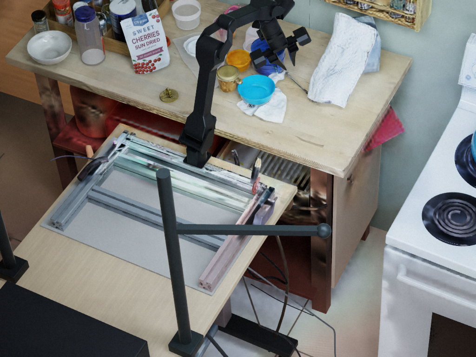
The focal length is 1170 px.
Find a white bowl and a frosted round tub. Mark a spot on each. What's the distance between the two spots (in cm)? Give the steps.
White bowl: pixel (39, 50), depth ≈ 379.9 cm
Frosted round tub: pixel (190, 19), depth ≈ 380.7 cm
Gap in the image plane ≈ 49.9 cm
Depth gap = 380.7 − 379.9 = 0.8 cm
Straight-line distance = √(gap in the image plane² + depth gap²) = √(49.9² + 0.8²) = 49.9 cm
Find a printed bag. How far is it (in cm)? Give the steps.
Location: (142, 41)
Edge pixels: (138, 15), (155, 70)
Span in the image = √((155 − 138)² + (70 − 15)²) = 58 px
True span ≈ 18.4 cm
Depth = focal length × true span / span in the image = 1170 × 18.4 / 58 = 371.2 cm
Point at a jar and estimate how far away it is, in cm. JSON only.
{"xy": [64, 16], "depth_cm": 381.3}
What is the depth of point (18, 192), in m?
4.622
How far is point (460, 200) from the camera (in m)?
3.290
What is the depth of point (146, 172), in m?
3.434
